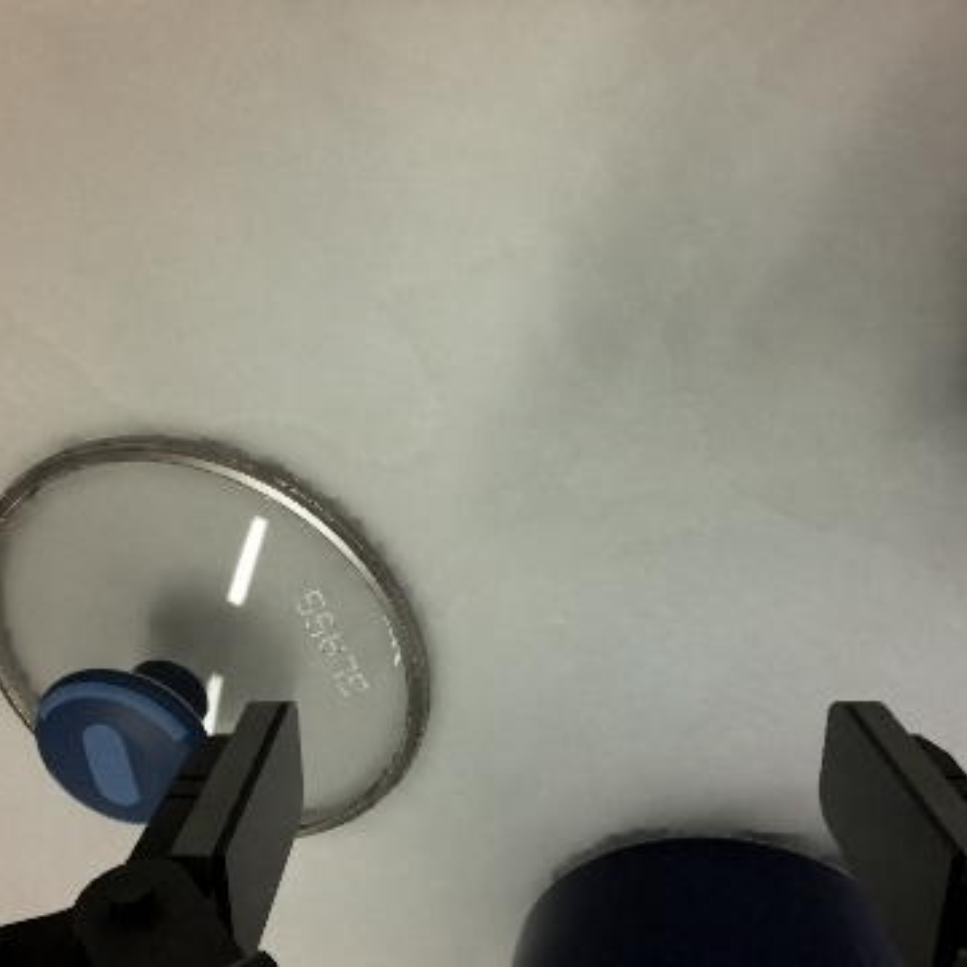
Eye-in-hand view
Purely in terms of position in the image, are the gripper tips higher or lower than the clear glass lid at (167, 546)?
lower

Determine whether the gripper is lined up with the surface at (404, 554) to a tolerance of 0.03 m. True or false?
false

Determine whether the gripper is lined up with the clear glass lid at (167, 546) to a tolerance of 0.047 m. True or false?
false

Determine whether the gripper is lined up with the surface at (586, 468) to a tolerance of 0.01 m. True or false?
false

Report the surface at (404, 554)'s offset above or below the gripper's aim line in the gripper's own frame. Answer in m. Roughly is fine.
0.02 m down

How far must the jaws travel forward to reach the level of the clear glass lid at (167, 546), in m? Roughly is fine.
about 0.13 m

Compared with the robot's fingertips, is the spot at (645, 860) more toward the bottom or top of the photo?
bottom

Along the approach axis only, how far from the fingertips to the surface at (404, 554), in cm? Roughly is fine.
about 13 cm

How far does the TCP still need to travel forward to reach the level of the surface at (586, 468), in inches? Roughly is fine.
about 5 in

